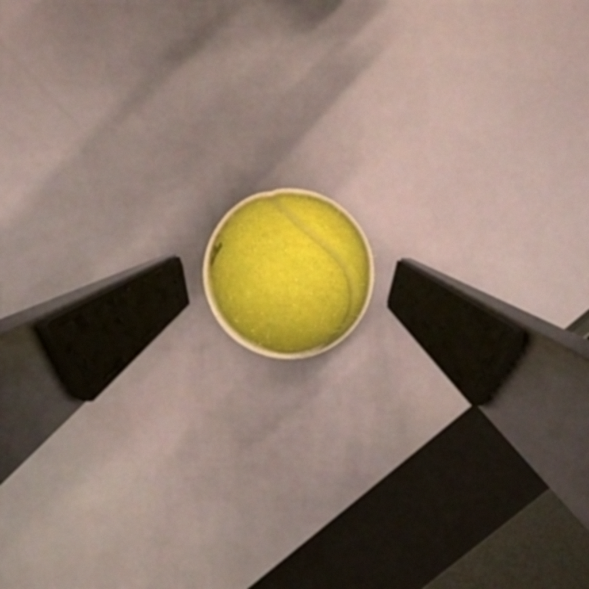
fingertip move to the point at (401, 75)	6.2 cm right, 9.6 cm up and 7.2 cm forward.
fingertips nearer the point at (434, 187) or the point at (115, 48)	The point at (434, 187).
